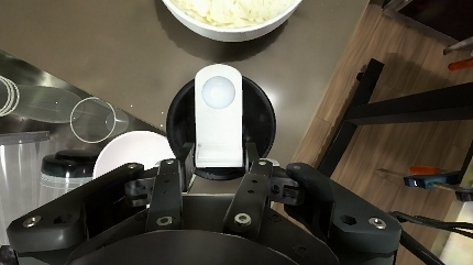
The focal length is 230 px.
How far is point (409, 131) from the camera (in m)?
1.208
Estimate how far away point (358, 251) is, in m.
0.078
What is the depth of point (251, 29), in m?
0.211
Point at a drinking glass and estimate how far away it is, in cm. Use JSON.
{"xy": [101, 119], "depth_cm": 44.9}
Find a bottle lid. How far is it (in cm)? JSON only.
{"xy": [213, 117], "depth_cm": 16.6}
